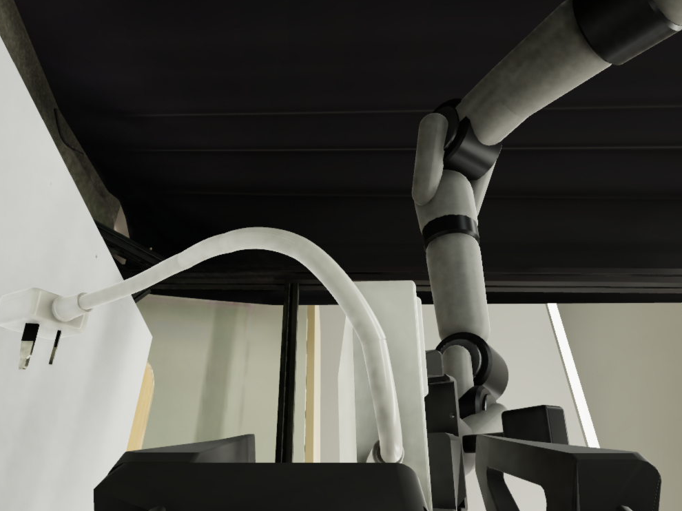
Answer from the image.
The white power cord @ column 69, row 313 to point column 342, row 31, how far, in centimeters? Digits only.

126.9

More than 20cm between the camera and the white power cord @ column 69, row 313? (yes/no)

Yes.

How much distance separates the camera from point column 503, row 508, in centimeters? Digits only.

17.9

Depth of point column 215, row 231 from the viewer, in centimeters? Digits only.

184.1

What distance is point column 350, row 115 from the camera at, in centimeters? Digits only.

159.0

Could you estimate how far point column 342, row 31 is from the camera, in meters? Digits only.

1.396

